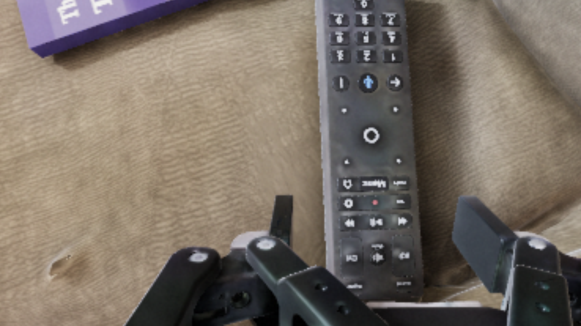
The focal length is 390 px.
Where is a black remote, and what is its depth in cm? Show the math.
Location: (364, 225)
Opposite edges: (321, 134), (413, 130)
Size in pixels = sqrt((413 - 321)^2 + (134 - 130)^2) = 92 px
True size: about 4.6 cm
Depth = focal length * true size / size in pixels = 390 * 4.6 / 92 = 19.5 cm
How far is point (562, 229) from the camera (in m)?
0.224
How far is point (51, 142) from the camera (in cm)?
21.7
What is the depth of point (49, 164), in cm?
21.5
